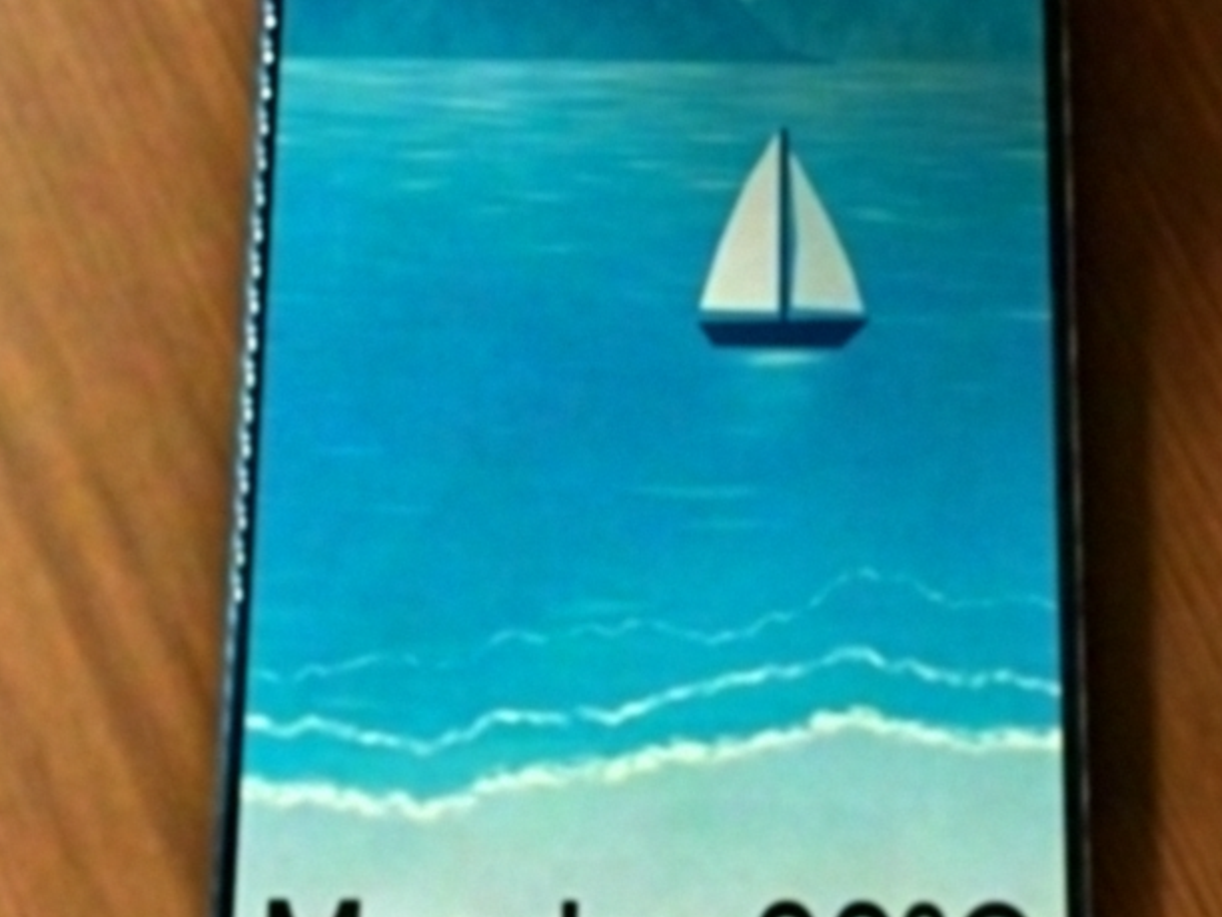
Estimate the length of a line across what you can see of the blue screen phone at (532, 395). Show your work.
Actual size ≈ 7.7 cm
Edges: (239, 395), (1076, 395)
Size in the image = 1076 - 239 = 837 px
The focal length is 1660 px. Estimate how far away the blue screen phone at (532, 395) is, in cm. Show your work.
Distance = focal length × actual size / size in the image = 1660 × 7.7 / 837 = 15.3 cm
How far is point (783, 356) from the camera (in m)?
0.154
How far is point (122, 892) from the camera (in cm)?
15.3
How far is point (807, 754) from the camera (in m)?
0.148
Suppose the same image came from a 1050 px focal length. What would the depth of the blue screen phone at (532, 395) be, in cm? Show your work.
Distance = focal length × actual size / size in the image = 1050 × 7.7 / 837 = 9.7 cm
